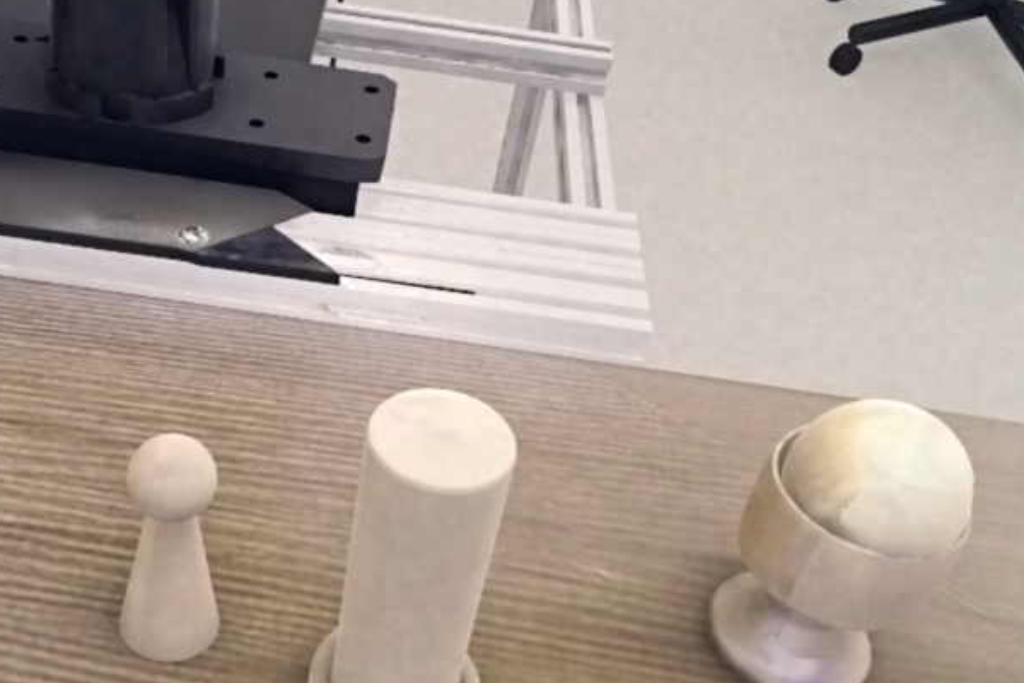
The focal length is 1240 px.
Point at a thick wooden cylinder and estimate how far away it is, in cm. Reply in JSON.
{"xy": [405, 670], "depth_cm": 26.1}
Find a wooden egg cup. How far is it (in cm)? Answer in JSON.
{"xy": [791, 583], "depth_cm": 28.9}
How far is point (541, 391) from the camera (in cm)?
39.3
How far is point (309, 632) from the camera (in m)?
0.31
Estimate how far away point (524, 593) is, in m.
0.33
